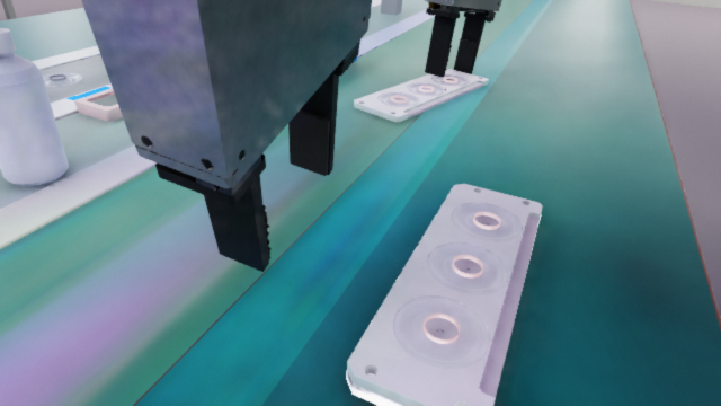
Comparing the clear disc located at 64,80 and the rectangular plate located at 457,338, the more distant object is the clear disc.
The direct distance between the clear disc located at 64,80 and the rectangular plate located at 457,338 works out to 601 mm.
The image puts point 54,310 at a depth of 283 mm.
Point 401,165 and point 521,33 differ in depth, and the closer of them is point 401,165.
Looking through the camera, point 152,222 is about 364 mm away.
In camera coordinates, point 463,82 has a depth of 693 mm.
